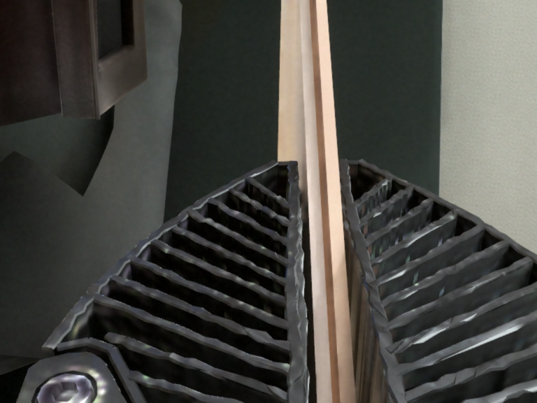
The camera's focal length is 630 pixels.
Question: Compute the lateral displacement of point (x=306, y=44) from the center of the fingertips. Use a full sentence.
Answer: Compared with the fingertips, point (x=306, y=44) sits off to the side by 0.001 m left.

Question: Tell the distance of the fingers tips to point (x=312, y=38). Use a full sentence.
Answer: The straight-line distance between the gripper tips and point (x=312, y=38) is 0.033 m.

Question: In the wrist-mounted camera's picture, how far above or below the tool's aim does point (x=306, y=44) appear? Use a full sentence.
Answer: In gripper coordinates, the vertical delta from the gripper's pointing axis to point (x=306, y=44) is 0.026 m up.

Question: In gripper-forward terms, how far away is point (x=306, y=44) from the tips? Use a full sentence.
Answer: Point (x=306, y=44) lies ahead of the gripper tips, along the gripper axis, by 0.013 m.

